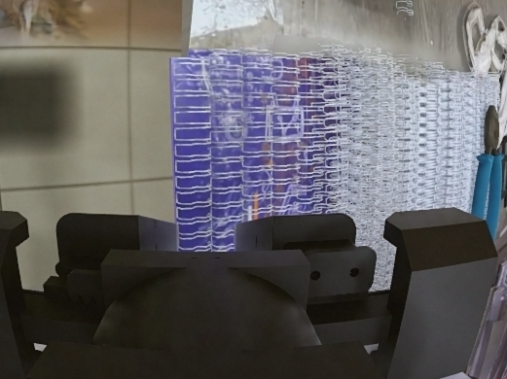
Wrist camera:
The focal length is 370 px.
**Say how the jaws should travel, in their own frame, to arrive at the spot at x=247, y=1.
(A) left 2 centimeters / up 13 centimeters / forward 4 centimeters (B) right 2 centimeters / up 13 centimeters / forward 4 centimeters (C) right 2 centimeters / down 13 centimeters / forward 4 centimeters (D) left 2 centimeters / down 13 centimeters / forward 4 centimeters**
B

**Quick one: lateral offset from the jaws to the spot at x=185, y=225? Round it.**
Left 1 centimeter.

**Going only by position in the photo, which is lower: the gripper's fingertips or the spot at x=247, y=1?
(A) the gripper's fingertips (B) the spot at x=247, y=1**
A

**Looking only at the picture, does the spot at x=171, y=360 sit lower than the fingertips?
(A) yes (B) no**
A

